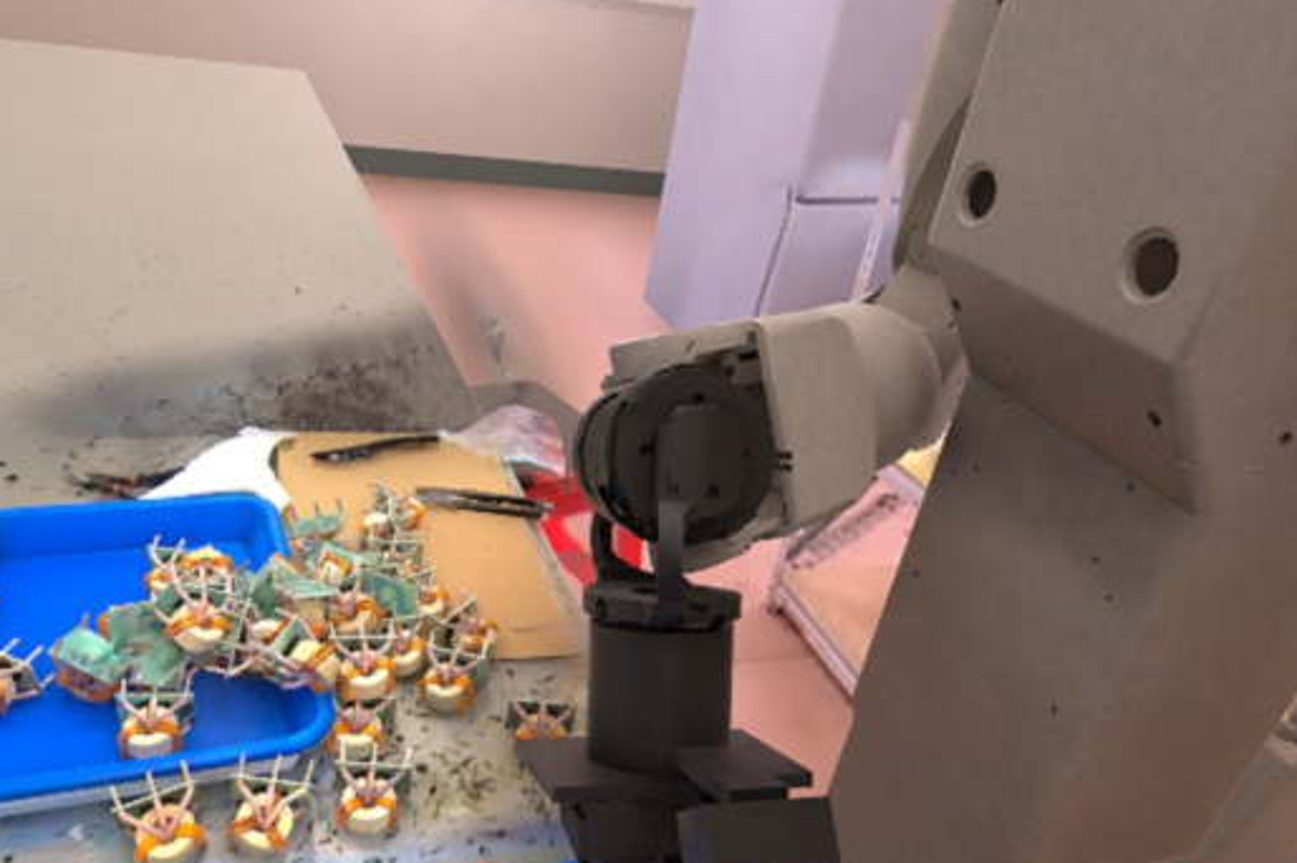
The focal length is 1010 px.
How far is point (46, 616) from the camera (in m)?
0.586
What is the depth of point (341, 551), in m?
0.608
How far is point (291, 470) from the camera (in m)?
0.774
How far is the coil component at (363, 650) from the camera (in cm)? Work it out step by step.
Actual span: about 4.2 cm
Opposite edges: (361, 623), (368, 698)
Span in the image = sqrt((368 - 361)^2 + (698 - 623)^2) = 75 px
Distance from the camera = focal length * actual span / span in the image = 1010 * 4.2 / 75 = 56.6 cm
